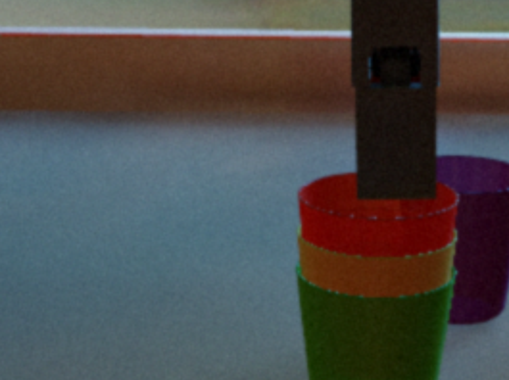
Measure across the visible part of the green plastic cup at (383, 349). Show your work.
Real size ≈ 6.6 cm
Endpoints: (305, 347), (443, 352)
Apparent size = √((443 − 305)² + (352 − 347)²) = 138 px
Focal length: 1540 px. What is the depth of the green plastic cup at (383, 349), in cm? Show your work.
Depth = focal length × real size ÷ apparent size = 1540 × 6.6 ÷ 138 = 73.7 cm
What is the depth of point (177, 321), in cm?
90.0
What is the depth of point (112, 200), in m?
1.124
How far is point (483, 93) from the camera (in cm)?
141.0
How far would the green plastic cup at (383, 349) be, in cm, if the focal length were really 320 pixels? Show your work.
Depth = focal length × real size ÷ apparent size = 320 × 6.6 ÷ 138 = 15.3 cm
